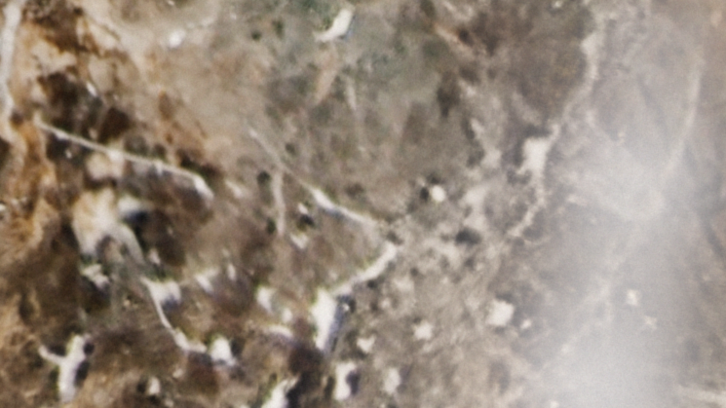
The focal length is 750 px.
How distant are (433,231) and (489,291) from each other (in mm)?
20

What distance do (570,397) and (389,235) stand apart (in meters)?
0.06

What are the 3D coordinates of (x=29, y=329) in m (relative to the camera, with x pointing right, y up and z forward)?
(-0.080, -0.030, 0.180)

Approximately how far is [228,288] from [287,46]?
2.45 inches

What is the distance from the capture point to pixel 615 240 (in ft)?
0.62

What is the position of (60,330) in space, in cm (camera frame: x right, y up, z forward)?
(-7.2, -3.0, 18.0)

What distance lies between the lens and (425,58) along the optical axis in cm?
19.1

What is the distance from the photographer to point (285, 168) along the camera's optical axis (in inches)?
7.34

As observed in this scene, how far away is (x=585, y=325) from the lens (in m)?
0.19

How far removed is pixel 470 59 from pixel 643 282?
0.07 metres

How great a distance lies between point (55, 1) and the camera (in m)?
0.19

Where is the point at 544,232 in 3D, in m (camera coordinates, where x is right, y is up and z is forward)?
(0.045, -0.007, 0.188)

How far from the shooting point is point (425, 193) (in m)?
0.19

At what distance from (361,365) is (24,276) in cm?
8.4

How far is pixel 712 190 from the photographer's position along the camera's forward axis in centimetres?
19.1

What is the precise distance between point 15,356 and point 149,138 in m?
0.06

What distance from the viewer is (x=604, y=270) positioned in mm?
188

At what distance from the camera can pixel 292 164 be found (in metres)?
0.19
